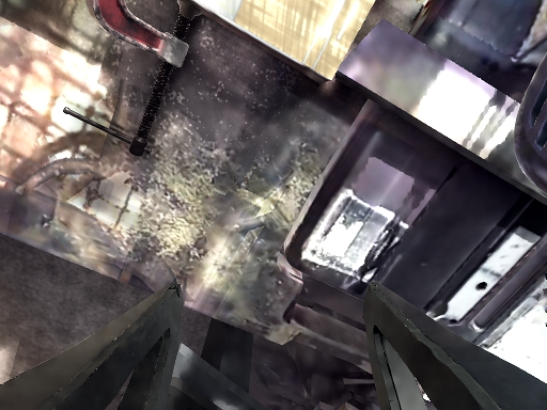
1. Quick one: depth of the red clamp at pixel <174, 46>?
8.0 inches
2. closest to cam between the spot at <384, 319> and the spot at <434, 33>?
the spot at <384, 319>
3. What's the distance from my viewpoint to the spot at <372, 33>?
7.8 inches
4. Distance, the spot at <372, 33> to the red clamp at pixel <174, 46>?
5.5 inches
5. Give me the depth of the spot at <402, 58>.
8.1 inches
6. The spot at <326, 184> is how far from the camera?
10.5 inches
7. Depth estimate for the spot at <380, 222>, please.
10.8 inches
